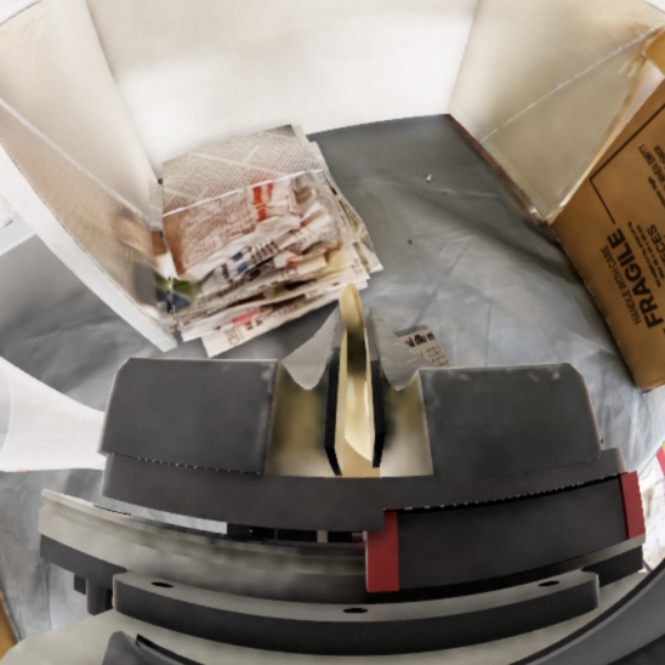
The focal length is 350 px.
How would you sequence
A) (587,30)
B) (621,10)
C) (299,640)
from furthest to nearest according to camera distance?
(587,30), (621,10), (299,640)

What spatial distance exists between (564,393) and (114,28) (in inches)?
14.56

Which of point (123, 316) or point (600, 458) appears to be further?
point (123, 316)

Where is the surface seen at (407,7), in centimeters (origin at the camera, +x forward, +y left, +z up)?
(25.2, -6.9, 33.7)

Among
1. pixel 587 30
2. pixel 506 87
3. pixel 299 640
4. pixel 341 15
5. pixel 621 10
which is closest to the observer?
pixel 299 640

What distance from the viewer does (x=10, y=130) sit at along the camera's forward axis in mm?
84

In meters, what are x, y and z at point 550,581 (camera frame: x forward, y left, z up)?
(0.026, -0.022, -0.027)

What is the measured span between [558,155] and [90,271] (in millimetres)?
401

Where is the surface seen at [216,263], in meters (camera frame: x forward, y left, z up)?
(0.272, 0.094, 0.054)

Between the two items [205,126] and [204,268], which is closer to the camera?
[204,268]

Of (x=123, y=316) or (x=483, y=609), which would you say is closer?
(x=483, y=609)

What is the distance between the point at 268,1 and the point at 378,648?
0.381 meters

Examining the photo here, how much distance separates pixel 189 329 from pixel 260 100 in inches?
9.88

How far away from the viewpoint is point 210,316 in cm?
27.0

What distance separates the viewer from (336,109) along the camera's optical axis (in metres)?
0.363

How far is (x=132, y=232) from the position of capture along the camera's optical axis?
23.5 centimetres

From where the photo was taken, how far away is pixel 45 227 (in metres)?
0.124

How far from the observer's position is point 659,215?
0.201 meters

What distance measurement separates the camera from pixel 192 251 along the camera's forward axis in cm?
27.6

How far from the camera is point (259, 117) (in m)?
0.337

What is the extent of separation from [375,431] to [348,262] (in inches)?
8.72

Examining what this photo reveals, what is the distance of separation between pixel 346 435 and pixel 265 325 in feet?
0.438

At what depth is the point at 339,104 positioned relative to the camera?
1.173 ft
